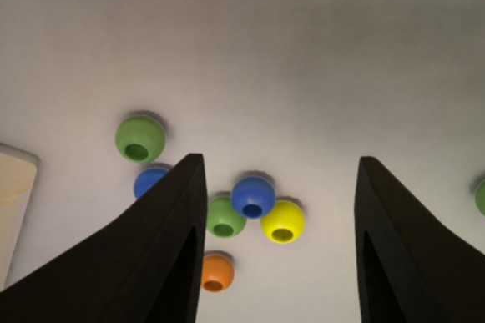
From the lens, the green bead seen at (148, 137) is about 21.1 centimeters away.
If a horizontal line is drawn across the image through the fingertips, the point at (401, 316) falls below it.
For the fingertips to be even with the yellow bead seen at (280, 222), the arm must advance 8.1 centimeters.
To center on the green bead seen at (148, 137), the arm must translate left.
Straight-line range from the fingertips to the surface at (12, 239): 19.8 centimeters.
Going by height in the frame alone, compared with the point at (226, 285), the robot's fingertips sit higher.
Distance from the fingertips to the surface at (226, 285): 16.6 centimeters.
